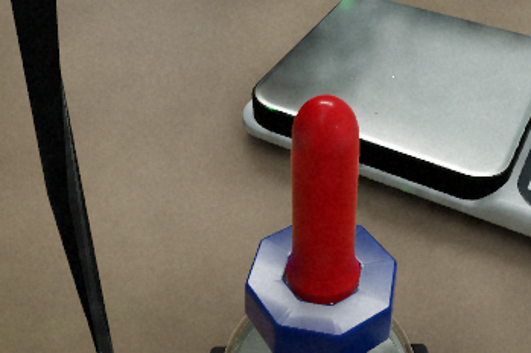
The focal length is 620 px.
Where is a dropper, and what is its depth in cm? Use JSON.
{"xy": [327, 227], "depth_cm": 12.8}
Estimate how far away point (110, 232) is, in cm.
30.1
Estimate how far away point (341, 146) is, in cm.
11.7
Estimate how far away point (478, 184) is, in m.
0.287
